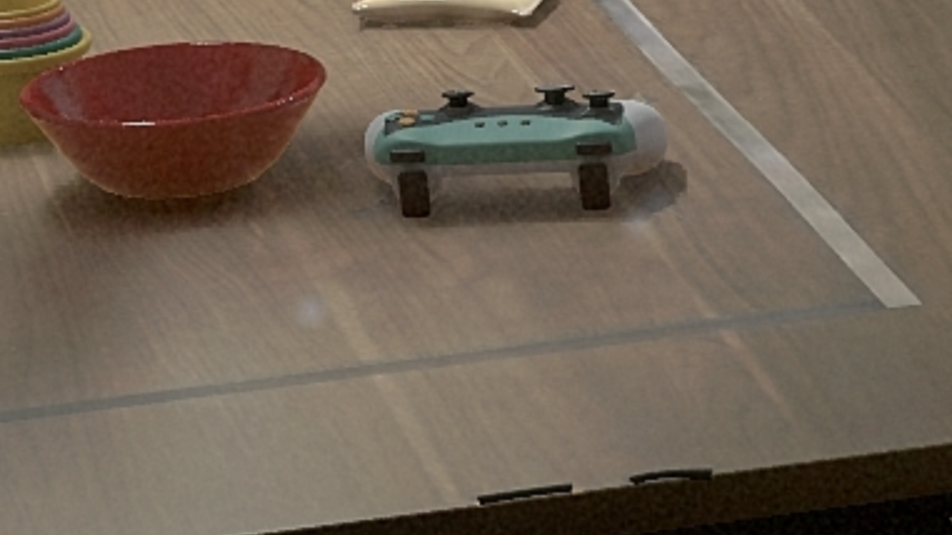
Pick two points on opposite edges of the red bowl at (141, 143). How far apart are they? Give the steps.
True size ≈ 14.1 cm
Edge pixels: (34, 121), (302, 121)
Size in the image = 302 − 34 = 268 px
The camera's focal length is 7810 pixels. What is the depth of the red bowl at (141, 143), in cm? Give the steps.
Depth = focal length × true size ÷ size in the image = 7810 × 14.1 ÷ 268 = 410.9 cm
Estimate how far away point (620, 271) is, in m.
3.940
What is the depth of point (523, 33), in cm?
440.4
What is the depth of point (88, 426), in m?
3.761
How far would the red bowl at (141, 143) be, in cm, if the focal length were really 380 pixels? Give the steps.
Depth = focal length × true size ÷ size in the image = 380 × 14.1 ÷ 268 = 20.0 cm
